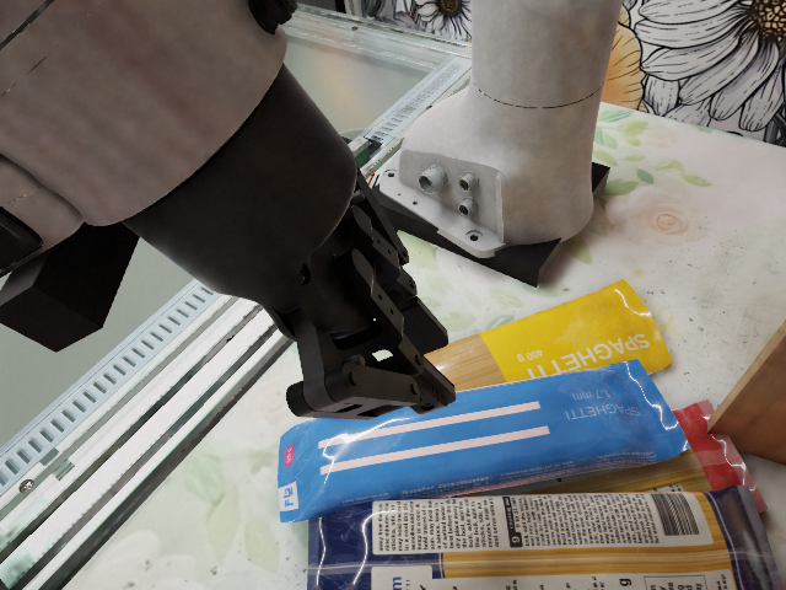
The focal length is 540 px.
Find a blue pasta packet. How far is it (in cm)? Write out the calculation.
Position in the image: (315, 478)
Edges: (277, 477), (669, 407)
Apparent size = √((669 - 277)² + (477 - 407)²) = 398 px
True size ≈ 28.2 cm
Depth = focal length × true size / apparent size = 540 × 28.2 / 398 = 38.3 cm
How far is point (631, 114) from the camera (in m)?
0.680
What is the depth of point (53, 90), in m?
0.123
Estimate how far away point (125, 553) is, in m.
0.395
